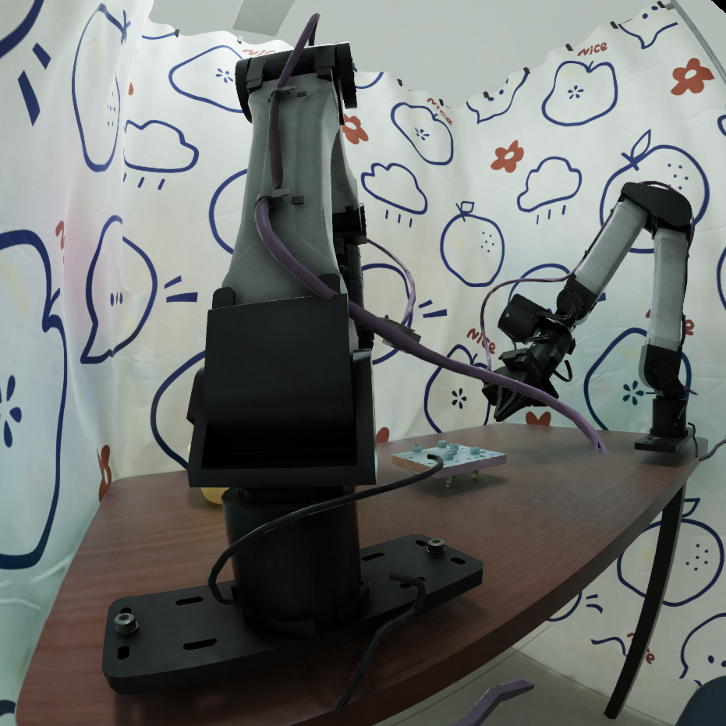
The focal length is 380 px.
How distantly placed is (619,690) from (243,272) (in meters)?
1.111

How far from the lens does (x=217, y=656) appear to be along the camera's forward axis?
109 mm

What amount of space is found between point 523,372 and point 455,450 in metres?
0.169

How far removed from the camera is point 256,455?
0.177m

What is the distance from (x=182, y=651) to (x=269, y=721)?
0.047m

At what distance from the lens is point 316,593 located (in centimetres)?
13.4

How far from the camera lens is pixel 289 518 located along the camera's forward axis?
12.9 centimetres

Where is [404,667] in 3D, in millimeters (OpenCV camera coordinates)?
(22, 142, 137)

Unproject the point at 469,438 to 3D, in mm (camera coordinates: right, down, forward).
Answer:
(237, 163, 804)

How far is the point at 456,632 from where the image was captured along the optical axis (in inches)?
6.39

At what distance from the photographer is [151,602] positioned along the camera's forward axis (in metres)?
0.144

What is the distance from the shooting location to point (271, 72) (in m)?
0.231

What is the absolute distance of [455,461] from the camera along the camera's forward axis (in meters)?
0.435

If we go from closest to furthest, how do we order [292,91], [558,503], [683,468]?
[292,91] → [558,503] → [683,468]

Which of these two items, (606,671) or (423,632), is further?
(606,671)

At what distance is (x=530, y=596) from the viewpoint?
186 millimetres

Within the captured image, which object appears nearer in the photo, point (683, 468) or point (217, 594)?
point (217, 594)

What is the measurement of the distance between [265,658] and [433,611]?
0.111 m

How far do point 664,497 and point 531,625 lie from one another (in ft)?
0.925

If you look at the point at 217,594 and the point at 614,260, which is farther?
the point at 614,260

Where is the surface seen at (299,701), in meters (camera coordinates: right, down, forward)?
(-0.026, 0.144, 0.114)

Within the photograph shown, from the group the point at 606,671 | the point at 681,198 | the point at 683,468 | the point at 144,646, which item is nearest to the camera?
the point at 144,646

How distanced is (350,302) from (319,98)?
163mm
